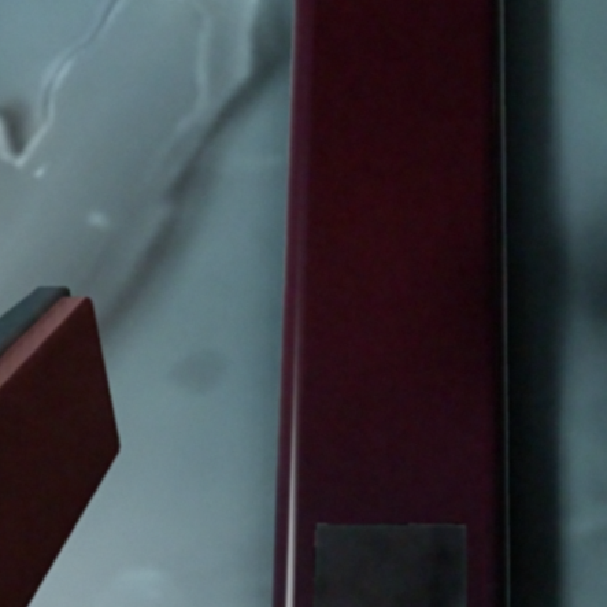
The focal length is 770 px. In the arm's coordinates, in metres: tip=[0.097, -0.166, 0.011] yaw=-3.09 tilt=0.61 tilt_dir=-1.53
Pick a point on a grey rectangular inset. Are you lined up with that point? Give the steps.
Grey rectangular inset: pixel (370, 585)
Spot straight below the gripper: (426, 405)
Gap right in the picture ≈ -0.011 m
Gap up in the picture ≈ -0.033 m
Picture right, in the arm's axes = (cos(yaw), sin(yaw)) = (cos(-3.09), sin(-3.09)) = (-0.999, -0.052)
Picture up, in the arm's axes = (-sin(yaw), cos(yaw)) = (0.052, -0.999)
Move = gap right × picture right + gap up × picture up = -0.011 × (-0.999, -0.052) + (-0.033) × (0.052, -0.999) = (0.009, 0.034) m
Target = tip + move = (0.097, -0.166) + (0.009, 0.034) = (0.106, -0.132) m
Length of the move = √(0.009² + 0.034²) = 0.035 m
Lined up (within 0.02 m)? 0.035 ≥ 0.02, so no
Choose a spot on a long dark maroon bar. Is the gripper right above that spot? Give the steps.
Long dark maroon bar: pixel (352, 393)
Spot straight below the gripper: (426, 405)
Gap right in the picture ≈ -0.015 m
Gap up in the picture ≈ 0.003 m
Picture right, in the arm's axes = (cos(yaw), sin(yaw)) = (cos(-3.09), sin(-3.09)) = (-0.999, -0.052)
Picture up, in the arm's axes = (-sin(yaw), cos(yaw)) = (0.052, -0.999)
Move = gap right × picture right + gap up × picture up = -0.015 × (-0.999, -0.052) + 0.003 × (0.052, -0.999) = (0.015, -0.002) m
Target = tip + move = (0.097, -0.166) + (0.015, -0.002) = (0.112, -0.168) m
Length of the move = √(0.015² + (-0.002)²) = 0.015 m
Lined up (within 0.02 m)? 0.015 < 0.02, so yes
